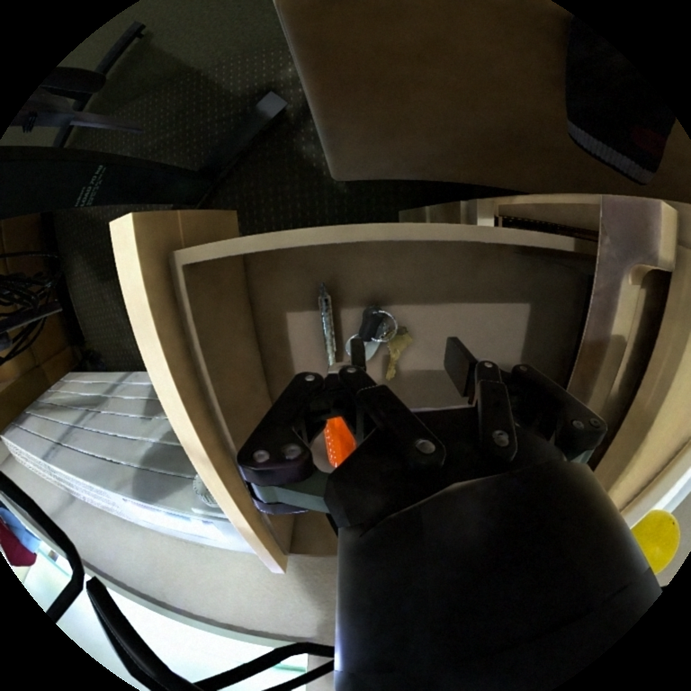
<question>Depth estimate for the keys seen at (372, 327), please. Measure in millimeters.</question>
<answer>Along the camera's viewing axis, the keys seen at (372, 327) is 226 millimeters out.</answer>
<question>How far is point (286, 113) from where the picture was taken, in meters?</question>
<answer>Point (286, 113) has a depth from the camera of 0.553 meters.</answer>
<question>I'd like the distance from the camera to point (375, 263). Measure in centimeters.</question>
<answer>From the lens, point (375, 263) is about 21.5 centimeters away.</answer>
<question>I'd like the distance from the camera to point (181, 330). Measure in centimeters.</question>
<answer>From the viewpoint of this photo, point (181, 330) is 14.1 centimeters away.</answer>
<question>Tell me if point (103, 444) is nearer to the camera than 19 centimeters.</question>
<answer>no</answer>
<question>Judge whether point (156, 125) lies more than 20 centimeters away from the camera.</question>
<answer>yes</answer>
